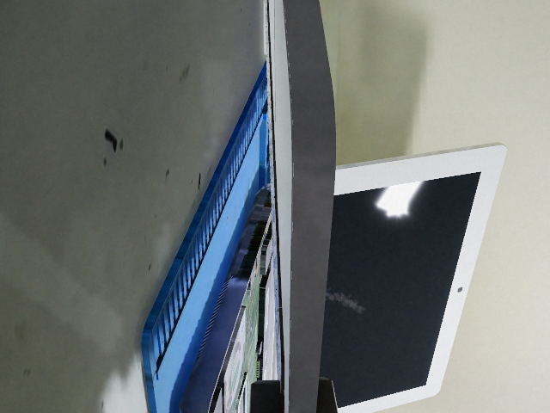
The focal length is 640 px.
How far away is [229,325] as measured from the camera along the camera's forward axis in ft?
1.067

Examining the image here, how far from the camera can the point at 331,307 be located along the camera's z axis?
53.6 centimetres

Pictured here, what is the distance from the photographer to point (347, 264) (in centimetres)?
51.3

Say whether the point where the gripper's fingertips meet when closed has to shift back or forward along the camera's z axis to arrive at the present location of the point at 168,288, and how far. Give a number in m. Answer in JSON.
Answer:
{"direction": "forward", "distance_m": 0.070}

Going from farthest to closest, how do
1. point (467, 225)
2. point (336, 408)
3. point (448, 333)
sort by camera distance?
1. point (448, 333)
2. point (467, 225)
3. point (336, 408)

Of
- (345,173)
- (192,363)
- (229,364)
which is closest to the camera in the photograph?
(192,363)

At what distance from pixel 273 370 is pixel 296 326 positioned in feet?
1.540

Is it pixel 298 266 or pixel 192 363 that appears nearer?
pixel 298 266

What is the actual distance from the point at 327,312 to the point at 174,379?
0.272 meters

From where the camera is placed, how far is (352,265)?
516 mm

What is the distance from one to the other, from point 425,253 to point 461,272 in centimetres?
5.3

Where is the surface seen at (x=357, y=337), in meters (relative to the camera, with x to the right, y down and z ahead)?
(0.073, 0.117, 0.570)

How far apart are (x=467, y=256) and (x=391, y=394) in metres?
0.173

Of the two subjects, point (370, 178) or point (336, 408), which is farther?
point (370, 178)

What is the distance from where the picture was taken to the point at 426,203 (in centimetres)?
50.4

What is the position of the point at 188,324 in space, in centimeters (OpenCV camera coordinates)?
(-4.0, 5.5, 29.5)

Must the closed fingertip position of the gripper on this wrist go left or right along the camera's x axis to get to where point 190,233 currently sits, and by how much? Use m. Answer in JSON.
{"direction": "left", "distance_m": 0.041}

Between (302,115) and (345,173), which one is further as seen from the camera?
(345,173)

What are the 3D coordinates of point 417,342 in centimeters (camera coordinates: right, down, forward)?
(13.5, 12.9, 60.4)

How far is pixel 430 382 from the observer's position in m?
0.650

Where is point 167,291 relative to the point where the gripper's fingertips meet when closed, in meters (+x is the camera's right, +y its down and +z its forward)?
(-0.046, -0.018, 0.069)

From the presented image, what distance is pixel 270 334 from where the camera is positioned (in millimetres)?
506

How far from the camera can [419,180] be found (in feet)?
1.601

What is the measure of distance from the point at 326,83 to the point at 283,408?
0.106m

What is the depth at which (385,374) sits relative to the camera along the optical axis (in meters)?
0.616

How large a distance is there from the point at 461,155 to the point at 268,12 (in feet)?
0.902

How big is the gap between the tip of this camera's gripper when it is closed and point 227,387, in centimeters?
17.0
